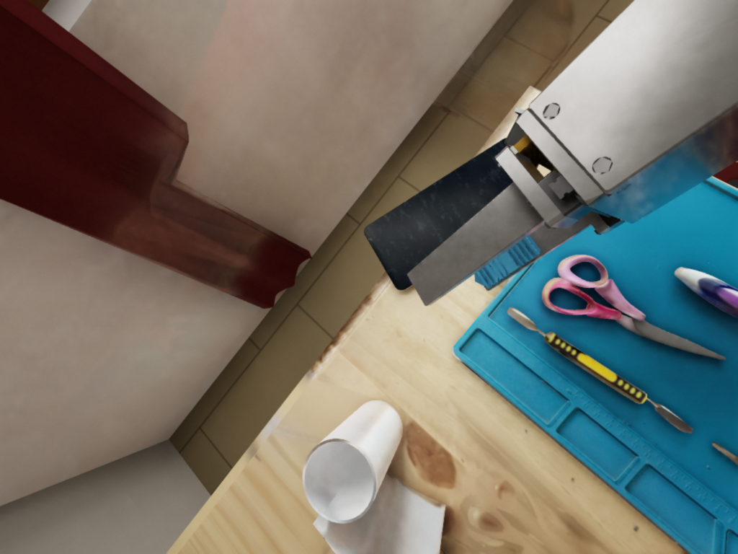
Relative to the camera, point (666,429) sits at a depth of 0.25 metres.
The z-distance from the camera to the white paper tube located at (352,465) is 0.26 metres.
The picture puts the pink scissors located at (611,291) at a depth of 0.26 metres.
In the comparison between point (153,237) and point (373,552), the closer to the camera is point (373,552).
A straight line from point (666,429) to point (481,326) would be 0.15 metres long.
The distance between the lens and the purple toothbrush located at (704,283) is 0.24 metres.
The estimated depth of point (481,326) from the camera is 0.29 metres.
